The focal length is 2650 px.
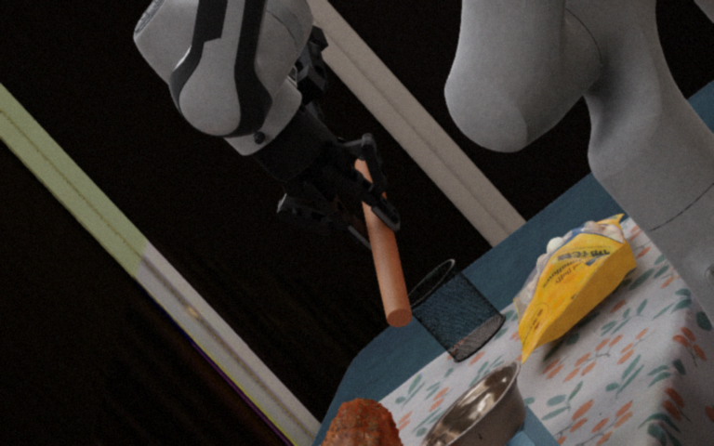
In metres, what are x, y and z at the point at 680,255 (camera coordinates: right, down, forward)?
(0.303, 0.031, 2.475)

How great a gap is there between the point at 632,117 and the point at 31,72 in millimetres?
1420

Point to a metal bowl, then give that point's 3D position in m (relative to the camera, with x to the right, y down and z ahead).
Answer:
[484,414], at (0.121, 0.182, 2.517)

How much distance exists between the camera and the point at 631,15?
2.449 metres

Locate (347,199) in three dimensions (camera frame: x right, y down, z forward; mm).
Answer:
(-15, -36, 3970)

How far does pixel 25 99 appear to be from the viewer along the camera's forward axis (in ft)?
11.962

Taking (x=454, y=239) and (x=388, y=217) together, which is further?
(x=454, y=239)

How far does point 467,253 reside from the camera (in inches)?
160.94

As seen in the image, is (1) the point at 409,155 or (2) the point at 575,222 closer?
(2) the point at 575,222

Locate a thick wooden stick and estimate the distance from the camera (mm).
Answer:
[392, 290], 2682 mm

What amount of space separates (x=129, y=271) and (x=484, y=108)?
1340mm

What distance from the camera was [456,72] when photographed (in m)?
2.407

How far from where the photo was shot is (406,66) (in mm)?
4093

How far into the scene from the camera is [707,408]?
263.5cm

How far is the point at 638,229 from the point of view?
3141 millimetres

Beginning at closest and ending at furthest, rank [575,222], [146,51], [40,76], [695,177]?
[695,177] → [146,51] → [575,222] → [40,76]

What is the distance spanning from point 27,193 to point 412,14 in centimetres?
76.5

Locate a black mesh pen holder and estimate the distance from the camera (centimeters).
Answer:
[485, 334], 326.5 centimeters

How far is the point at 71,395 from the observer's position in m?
3.652

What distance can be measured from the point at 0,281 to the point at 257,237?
39.9 centimetres
